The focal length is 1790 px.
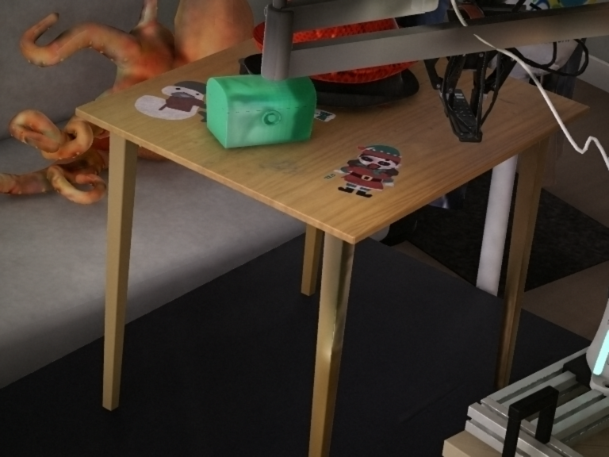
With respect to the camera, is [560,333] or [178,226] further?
[178,226]

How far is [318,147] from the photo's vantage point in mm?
2517

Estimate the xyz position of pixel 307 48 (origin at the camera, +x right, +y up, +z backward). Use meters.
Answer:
(0.003, 0.173, -1.716)

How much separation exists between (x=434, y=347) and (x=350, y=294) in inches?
8.06

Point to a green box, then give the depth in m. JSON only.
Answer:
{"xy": [291, 108], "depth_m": 2.489}

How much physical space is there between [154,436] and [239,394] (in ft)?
0.595

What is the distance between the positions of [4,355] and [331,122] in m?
0.767

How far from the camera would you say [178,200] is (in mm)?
3416

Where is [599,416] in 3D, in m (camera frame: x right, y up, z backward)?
(0.381, -0.242, -2.315)

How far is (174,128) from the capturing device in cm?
252.7

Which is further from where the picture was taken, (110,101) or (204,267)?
(204,267)

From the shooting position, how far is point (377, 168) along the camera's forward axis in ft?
8.121

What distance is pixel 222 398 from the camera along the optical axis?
284.6 centimetres

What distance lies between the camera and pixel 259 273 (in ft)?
10.499

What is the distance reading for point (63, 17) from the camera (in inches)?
140.07

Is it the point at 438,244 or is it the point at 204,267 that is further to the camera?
the point at 438,244

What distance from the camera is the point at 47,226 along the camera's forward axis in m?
3.278

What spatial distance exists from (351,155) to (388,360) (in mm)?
586
